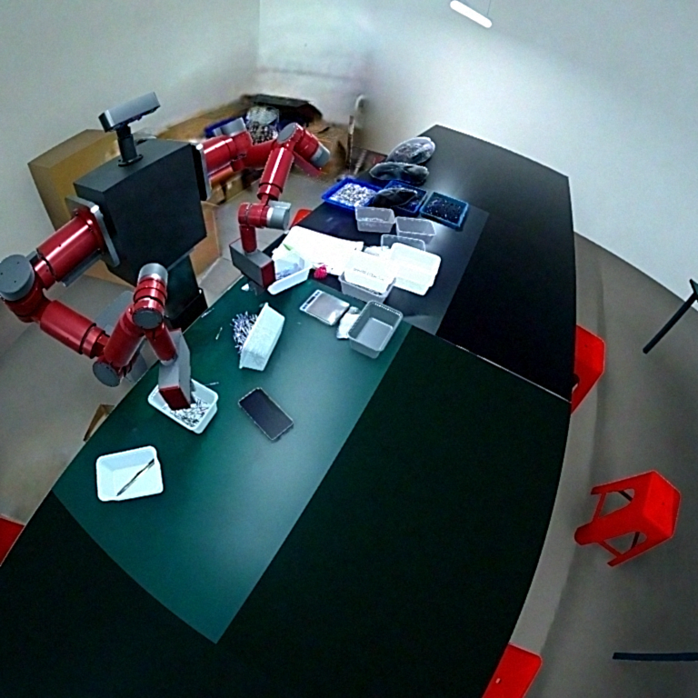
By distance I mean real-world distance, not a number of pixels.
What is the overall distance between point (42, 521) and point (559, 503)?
2.166 m

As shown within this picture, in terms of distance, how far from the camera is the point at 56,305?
632 mm

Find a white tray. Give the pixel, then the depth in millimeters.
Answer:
[286,260], 1205 millimeters

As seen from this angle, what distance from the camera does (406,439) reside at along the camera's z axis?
0.887m

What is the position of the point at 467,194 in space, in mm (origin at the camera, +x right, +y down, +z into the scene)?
(669, -875, 1791)

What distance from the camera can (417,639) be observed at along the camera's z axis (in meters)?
0.586

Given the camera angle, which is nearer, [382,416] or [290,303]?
[382,416]

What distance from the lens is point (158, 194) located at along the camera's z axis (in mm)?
753

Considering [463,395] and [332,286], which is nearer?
[463,395]

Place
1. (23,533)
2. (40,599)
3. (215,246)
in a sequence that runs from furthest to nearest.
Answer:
(215,246) > (23,533) > (40,599)

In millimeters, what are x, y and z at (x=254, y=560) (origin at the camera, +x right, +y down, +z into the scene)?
(-212, 471, 673)

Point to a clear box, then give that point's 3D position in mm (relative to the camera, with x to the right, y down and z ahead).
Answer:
(377,324), at (90, -76, 1109)

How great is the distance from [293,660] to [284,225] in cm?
99.5

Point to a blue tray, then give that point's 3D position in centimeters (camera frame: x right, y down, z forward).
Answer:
[425, 215], at (35.6, -61.7, 153.6)

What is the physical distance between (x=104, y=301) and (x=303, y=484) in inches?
85.24

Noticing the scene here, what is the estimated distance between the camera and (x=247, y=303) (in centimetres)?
112.0

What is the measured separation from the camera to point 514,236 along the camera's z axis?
1572mm

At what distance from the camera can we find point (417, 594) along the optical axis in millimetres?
652

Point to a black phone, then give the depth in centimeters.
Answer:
(271, 419), 87.8 centimeters

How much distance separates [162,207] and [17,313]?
45.8cm

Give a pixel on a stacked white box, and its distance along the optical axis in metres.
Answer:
[375,264], 1.158 metres

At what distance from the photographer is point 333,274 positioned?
1242mm
